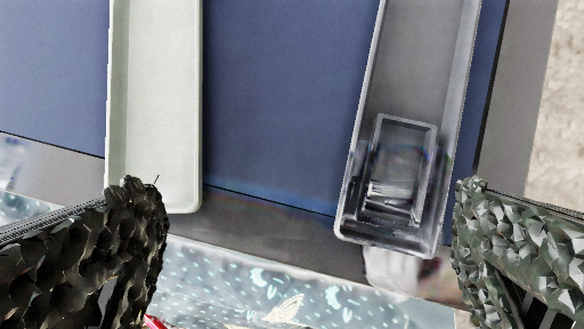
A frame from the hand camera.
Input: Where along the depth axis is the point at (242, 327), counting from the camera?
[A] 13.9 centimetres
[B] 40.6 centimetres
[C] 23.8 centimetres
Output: B
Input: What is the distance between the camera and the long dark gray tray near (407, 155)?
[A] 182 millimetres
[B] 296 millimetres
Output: A
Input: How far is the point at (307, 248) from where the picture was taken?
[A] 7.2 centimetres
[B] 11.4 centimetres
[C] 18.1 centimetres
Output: C
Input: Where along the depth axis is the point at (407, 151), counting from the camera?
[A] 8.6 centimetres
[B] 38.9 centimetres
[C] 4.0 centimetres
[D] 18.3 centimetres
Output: D
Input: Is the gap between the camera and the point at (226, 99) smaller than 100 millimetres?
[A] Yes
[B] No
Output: B
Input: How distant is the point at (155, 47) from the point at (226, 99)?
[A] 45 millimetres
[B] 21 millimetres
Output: A
